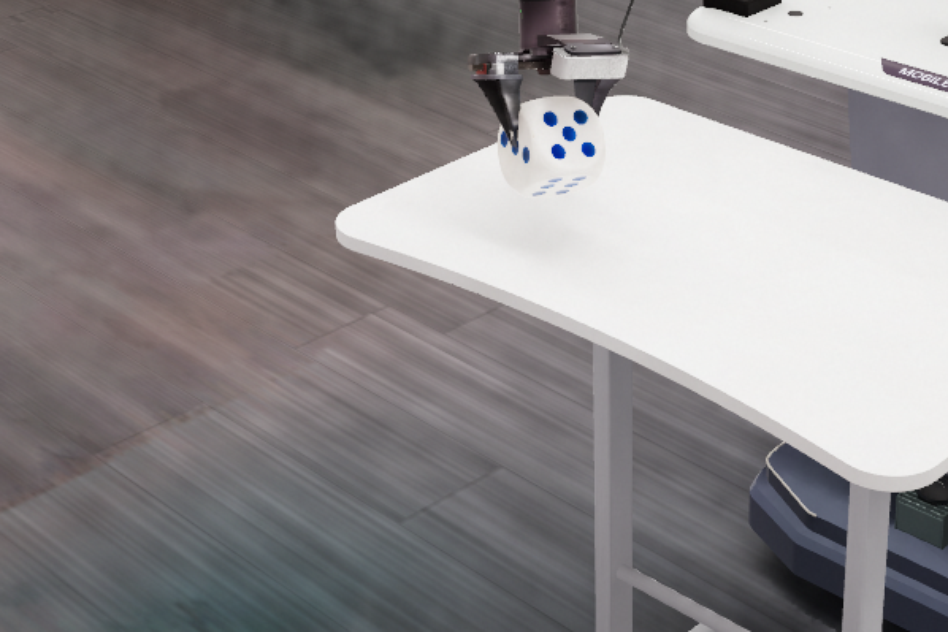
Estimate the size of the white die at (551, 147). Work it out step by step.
Actual span ≈ 10.9 cm
Endpoints: (497, 147), (605, 147)
Span in the image = 605 − 497 = 108 px
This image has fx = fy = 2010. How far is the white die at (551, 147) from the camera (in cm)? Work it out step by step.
Distance from the camera = focal length × actual span ÷ span in the image = 2010 × 10.9 ÷ 108 = 202.9 cm
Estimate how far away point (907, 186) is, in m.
2.368
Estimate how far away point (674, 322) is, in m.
1.851
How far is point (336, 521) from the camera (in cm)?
270.5
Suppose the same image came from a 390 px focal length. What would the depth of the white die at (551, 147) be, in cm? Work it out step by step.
Distance from the camera = focal length × actual span ÷ span in the image = 390 × 10.9 ÷ 108 = 39.4 cm
